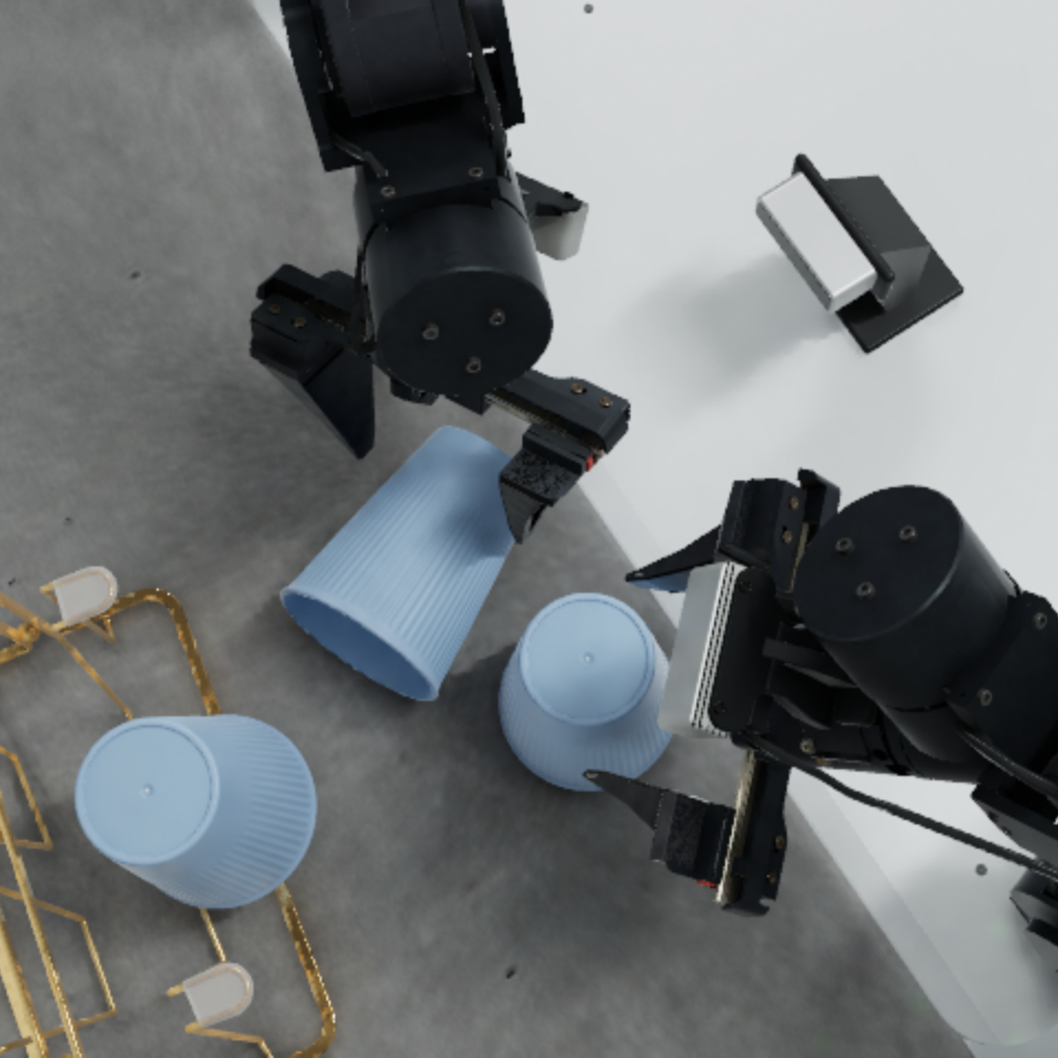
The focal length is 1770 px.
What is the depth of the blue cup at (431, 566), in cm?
80.5
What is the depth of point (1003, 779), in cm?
57.7
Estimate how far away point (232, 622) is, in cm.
84.0
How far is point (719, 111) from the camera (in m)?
0.905
